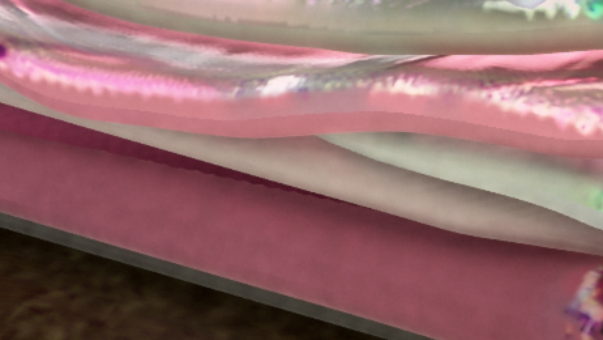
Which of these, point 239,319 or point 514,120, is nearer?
point 514,120

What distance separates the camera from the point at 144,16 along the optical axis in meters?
0.44

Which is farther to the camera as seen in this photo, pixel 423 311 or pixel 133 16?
pixel 133 16

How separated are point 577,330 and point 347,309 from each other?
0.157 ft

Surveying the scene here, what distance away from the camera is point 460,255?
406 millimetres

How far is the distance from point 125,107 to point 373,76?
5.6 centimetres

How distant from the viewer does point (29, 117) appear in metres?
0.46

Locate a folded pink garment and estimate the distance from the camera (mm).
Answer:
[332, 239], 416 mm

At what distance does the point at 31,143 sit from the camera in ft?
1.49

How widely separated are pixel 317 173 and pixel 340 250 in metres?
0.01

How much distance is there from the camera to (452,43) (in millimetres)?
389

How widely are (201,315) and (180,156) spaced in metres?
0.04

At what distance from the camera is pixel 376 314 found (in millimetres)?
414

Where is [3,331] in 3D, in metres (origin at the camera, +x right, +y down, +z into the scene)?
(-0.060, 0.033, 0.465)

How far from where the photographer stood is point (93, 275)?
18.76 inches

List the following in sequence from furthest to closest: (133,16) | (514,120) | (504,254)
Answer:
(133,16) → (504,254) → (514,120)

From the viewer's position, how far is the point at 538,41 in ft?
1.25

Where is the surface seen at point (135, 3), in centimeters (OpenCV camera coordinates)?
(-3.2, -3.2, 43.6)
